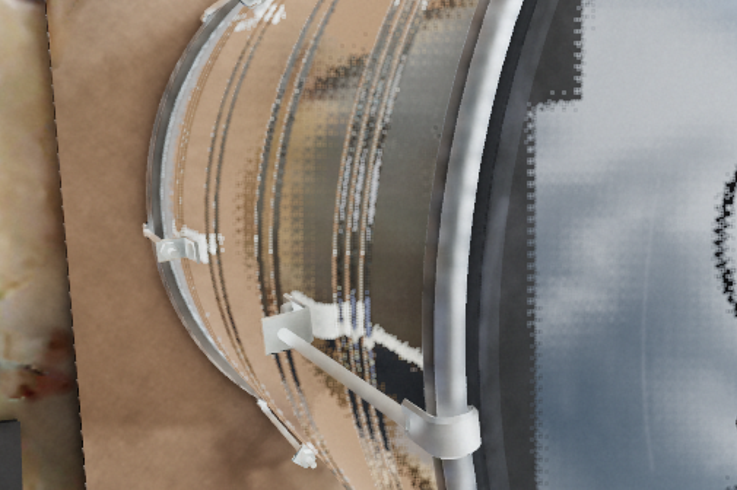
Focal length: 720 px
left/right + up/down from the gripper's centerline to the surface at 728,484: Move 10.3 cm to the right and 12.6 cm down to align with the surface at 728,484.
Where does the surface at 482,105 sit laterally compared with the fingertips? About 2.2 cm to the right.
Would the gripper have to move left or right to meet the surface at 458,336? Looks like right.
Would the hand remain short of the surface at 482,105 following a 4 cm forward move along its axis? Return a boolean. True
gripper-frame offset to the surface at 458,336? In gripper coordinates, the offset from the fingertips to the surface at 458,336 is 1.7 cm to the right, 5.3 cm down and 7.4 cm forward.
